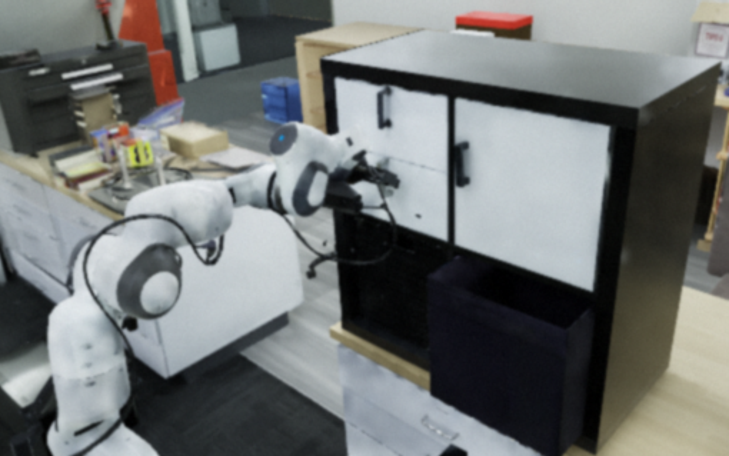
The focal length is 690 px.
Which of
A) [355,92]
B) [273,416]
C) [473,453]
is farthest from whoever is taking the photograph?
[273,416]

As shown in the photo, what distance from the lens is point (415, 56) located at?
1573 millimetres

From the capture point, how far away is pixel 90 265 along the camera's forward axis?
3.528 feet

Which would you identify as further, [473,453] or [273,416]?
[273,416]

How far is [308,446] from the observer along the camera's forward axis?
2.72m

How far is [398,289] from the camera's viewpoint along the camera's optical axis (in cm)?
176.5

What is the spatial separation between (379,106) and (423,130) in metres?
0.11

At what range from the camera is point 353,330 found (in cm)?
191.0

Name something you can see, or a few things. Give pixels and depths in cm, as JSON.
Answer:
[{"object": "tan carton", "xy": [189, 146], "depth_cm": 326.3}, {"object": "book", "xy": [96, 172], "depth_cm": 300.9}, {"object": "counter drawer", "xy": [376, 420], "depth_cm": 196.2}, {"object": "black cabinet", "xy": [473, 150], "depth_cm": 140.1}]

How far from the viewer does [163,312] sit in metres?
1.06

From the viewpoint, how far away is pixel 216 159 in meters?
3.24

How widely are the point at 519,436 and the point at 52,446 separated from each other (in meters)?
0.91

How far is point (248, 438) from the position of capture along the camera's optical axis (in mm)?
2780

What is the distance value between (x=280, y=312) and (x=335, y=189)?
2083 mm

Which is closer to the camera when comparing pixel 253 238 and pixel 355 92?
pixel 355 92

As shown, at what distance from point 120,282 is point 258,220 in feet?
7.01

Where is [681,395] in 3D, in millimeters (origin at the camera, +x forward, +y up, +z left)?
(1634, -398, -754)

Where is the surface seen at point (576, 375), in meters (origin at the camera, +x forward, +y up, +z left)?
(1.361, -0.292, -0.421)
